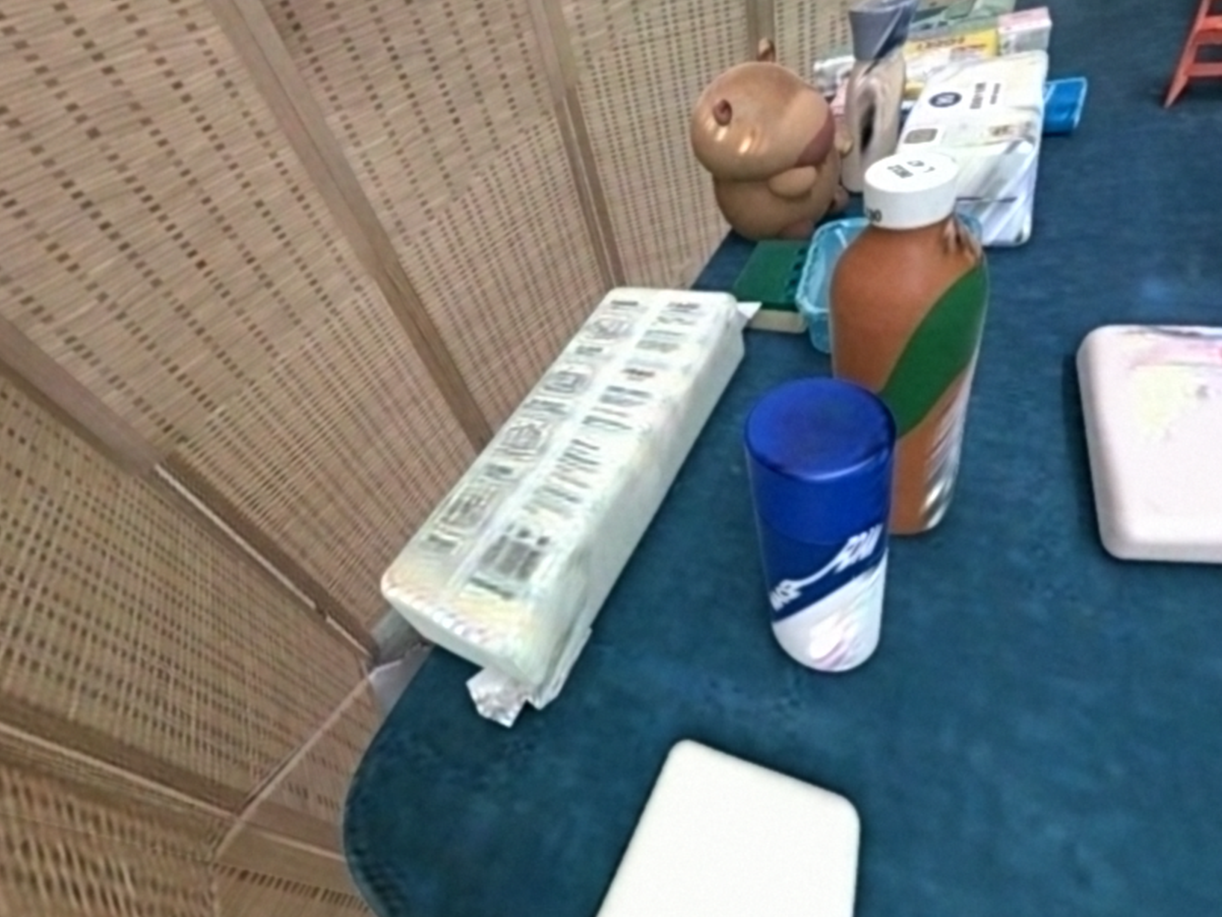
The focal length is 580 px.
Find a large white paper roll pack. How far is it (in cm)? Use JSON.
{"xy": [616, 427], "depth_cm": 36.0}
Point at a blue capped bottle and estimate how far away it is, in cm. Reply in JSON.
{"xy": [803, 589], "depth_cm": 24.0}
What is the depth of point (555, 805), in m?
0.277
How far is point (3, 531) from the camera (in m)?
0.520
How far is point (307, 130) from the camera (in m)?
0.905
